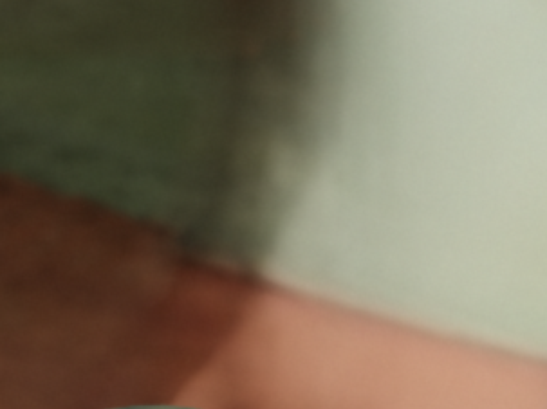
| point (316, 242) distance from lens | 13.4 cm |
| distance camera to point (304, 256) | 13.5 cm |
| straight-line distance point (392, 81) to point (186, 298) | 2.8 cm |
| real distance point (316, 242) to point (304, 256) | 0.2 cm |
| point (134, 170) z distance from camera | 12.8 cm |
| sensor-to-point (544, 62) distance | 13.1 cm |
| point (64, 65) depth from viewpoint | 12.2 cm |
